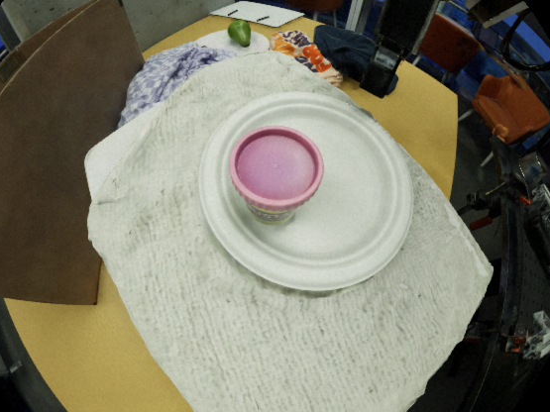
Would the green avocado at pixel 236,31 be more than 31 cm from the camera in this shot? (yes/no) Yes.
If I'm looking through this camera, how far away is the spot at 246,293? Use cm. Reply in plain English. 14.3 cm from the camera.
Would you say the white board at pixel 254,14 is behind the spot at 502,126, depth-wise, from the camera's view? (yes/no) No.
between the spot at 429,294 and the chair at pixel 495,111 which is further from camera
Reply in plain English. Looks like the chair at pixel 495,111.
